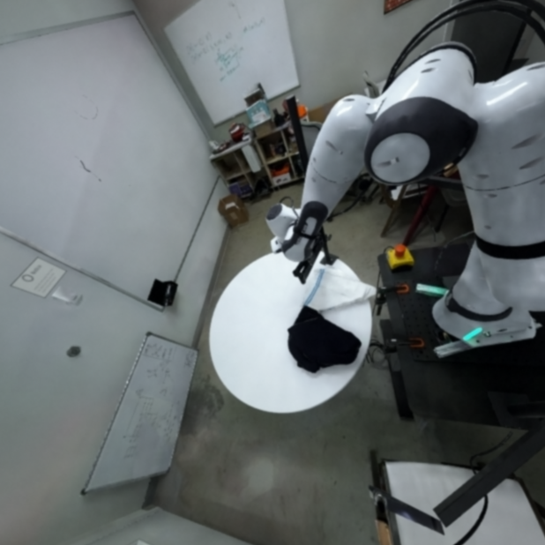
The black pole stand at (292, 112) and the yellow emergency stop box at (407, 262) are 663 mm apart.
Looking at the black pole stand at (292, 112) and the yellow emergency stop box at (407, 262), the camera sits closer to the black pole stand.
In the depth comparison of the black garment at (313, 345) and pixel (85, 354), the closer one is the black garment at (313, 345).
